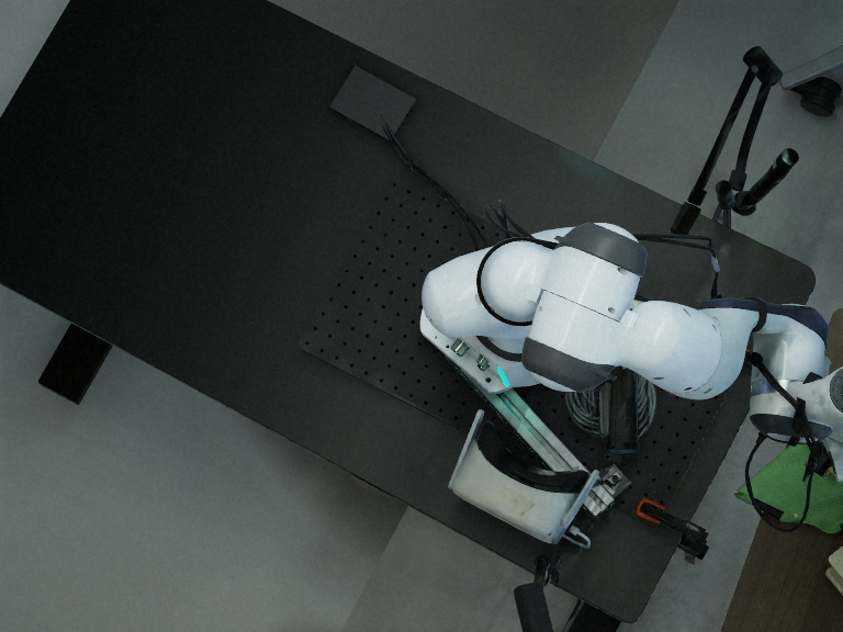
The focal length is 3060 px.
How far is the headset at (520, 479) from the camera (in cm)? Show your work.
Actual size ~ 19.0 cm
Opposite edges: (462, 449), (578, 510)
Apparent size = sqrt((578 - 462)**2 + (510 - 449)**2) = 131 px
Depth = focal length * actual size / apparent size = 3060 * 19.0 / 131 = 443.8 cm
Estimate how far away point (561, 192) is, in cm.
461.0
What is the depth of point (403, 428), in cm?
453.8
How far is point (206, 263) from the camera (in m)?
4.619
